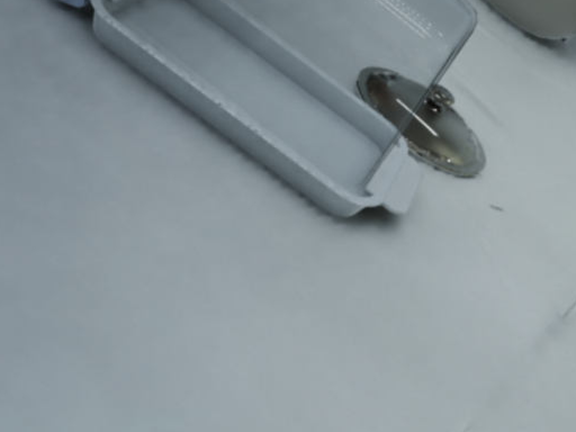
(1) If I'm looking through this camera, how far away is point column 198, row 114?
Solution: 31.9 centimetres.
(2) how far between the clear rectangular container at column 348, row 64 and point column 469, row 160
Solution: 16.9 centimetres.
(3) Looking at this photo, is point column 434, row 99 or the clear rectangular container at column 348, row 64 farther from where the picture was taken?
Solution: Point column 434, row 99.
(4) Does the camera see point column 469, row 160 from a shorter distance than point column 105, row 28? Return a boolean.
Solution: False
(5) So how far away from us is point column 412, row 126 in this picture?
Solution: 41.9 centimetres.
